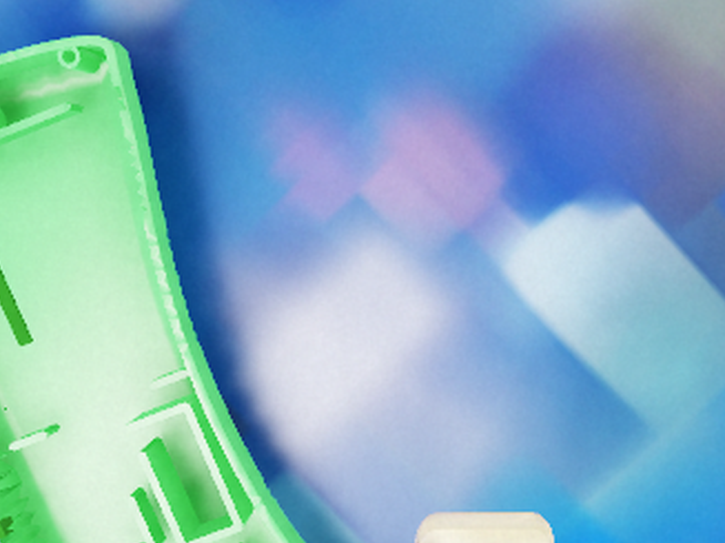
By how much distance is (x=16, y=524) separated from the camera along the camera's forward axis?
0.136m

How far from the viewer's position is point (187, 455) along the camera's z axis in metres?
0.137

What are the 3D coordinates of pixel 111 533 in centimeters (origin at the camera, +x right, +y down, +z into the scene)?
(-3.7, 3.9, 13.9)

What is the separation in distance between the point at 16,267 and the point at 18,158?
15mm

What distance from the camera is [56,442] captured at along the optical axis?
13.9 centimetres

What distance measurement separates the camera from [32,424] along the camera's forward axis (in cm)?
13.9

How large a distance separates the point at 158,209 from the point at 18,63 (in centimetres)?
2.6

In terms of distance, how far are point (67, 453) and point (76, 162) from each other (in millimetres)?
42

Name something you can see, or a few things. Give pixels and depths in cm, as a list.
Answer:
- green lighter casing [43, 404]: 13.8 cm

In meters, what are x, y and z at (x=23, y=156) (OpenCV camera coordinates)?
(-0.047, -0.016, 0.135)

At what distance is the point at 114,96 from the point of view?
13.2 centimetres

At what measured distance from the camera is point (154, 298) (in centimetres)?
13.5

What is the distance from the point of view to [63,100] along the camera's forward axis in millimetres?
133

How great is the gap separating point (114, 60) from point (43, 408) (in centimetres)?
5.1

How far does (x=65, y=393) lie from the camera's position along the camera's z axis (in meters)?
0.138
